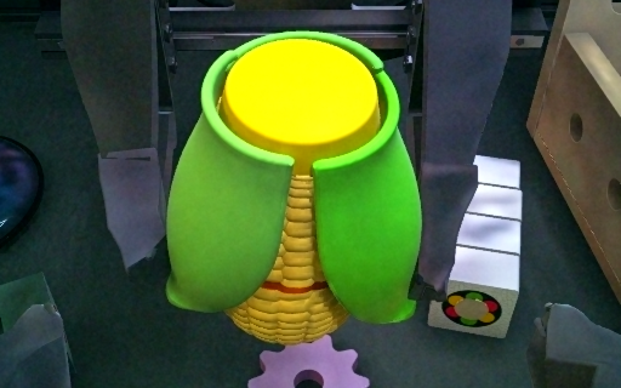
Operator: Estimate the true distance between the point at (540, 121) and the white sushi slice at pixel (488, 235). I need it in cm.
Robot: 12.8
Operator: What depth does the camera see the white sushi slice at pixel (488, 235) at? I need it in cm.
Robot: 35.0
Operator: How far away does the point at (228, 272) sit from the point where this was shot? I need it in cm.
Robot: 13.2
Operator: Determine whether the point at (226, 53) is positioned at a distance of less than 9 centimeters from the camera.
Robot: nope
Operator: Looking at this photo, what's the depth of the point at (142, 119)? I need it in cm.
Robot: 16.0
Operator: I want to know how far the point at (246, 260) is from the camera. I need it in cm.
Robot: 12.9
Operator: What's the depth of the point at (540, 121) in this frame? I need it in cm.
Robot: 44.6
